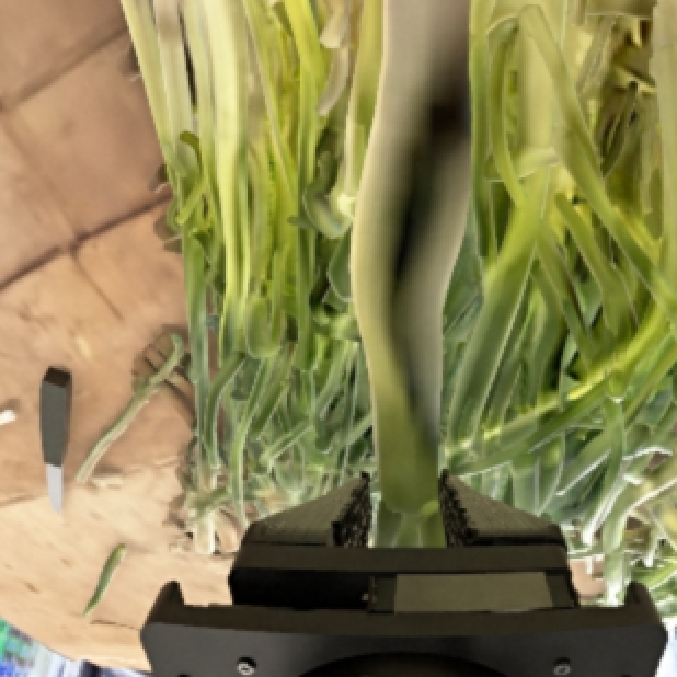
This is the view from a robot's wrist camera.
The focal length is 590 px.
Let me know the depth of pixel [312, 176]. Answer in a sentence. It's roughly 20.0 cm from the lens.
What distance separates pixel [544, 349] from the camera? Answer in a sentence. It's 23.2 cm away.
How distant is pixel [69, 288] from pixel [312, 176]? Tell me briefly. Estimated: 16.2 cm.
